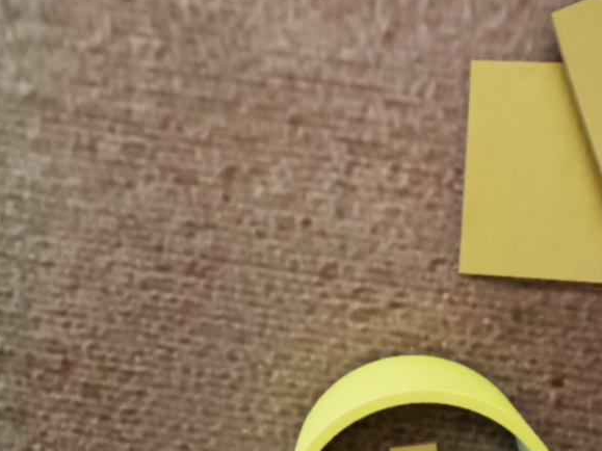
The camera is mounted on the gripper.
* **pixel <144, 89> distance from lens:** 5.0 in
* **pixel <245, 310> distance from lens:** 4.8 in
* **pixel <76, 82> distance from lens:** 5.2 in
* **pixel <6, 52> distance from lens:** 5.4 in
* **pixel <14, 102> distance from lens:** 5.4 in
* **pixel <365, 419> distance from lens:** 4.5 in
